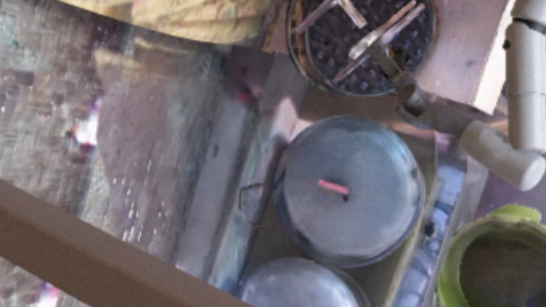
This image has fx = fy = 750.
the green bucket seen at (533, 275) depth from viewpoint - 2.7 meters
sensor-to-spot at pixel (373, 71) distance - 2.1 meters
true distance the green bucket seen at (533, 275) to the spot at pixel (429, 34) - 1.1 meters
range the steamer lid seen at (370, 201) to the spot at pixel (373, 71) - 0.4 meters
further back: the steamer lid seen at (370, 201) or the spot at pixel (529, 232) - the spot at pixel (529, 232)
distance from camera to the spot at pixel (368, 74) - 2.1 meters
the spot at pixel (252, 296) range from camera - 2.5 meters
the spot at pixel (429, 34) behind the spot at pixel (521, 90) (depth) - 0.4 meters
